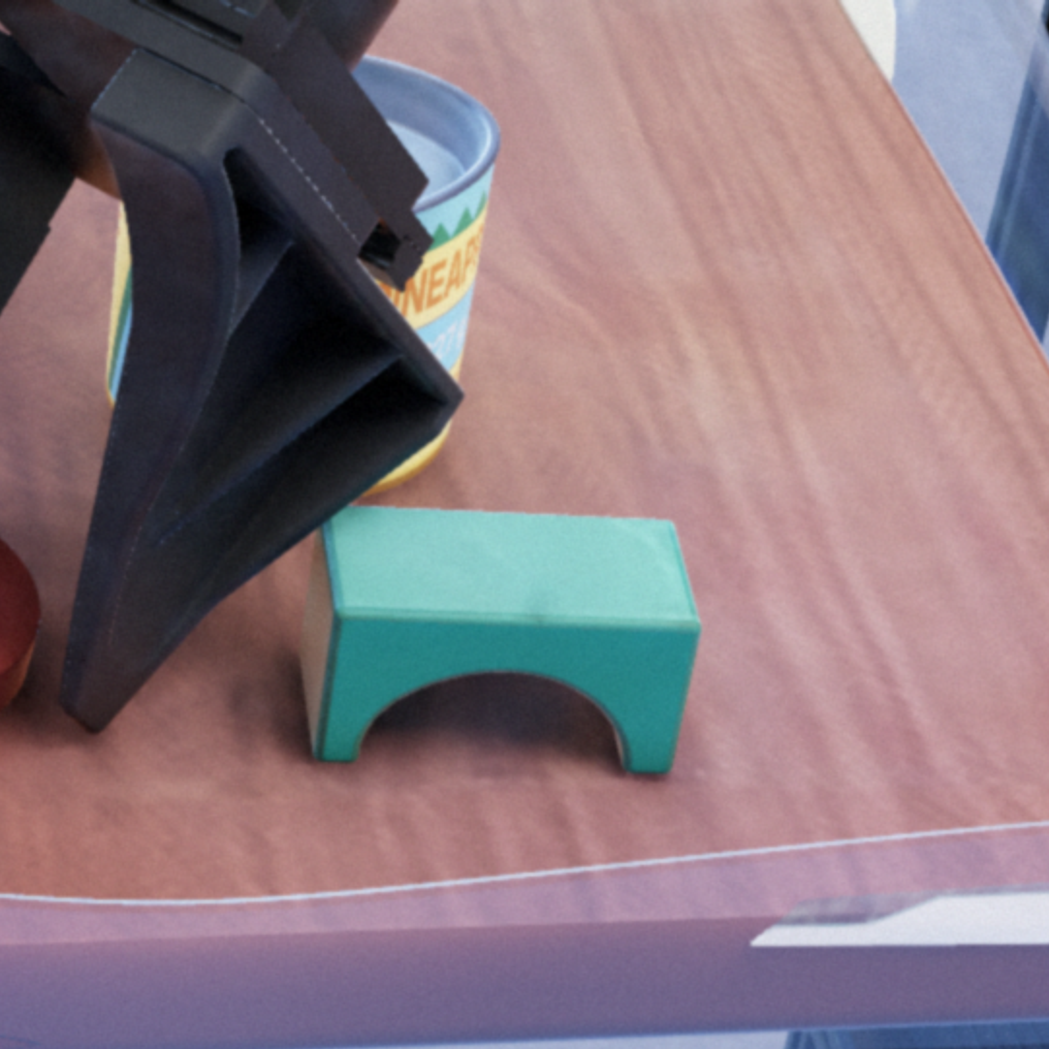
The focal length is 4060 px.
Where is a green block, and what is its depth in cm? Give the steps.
Position in the image: (534, 607)
Edge pixels: (300, 633), (697, 647)
Span in the image = sqrt((697 - 300)^2 + (647 - 633)^2) = 397 px
Actual span: about 6.5 cm
Depth = focal length * actual span / span in the image = 4060 * 6.5 / 397 = 66.5 cm
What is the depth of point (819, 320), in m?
0.79
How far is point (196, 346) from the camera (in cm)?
59.6
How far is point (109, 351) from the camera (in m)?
0.73
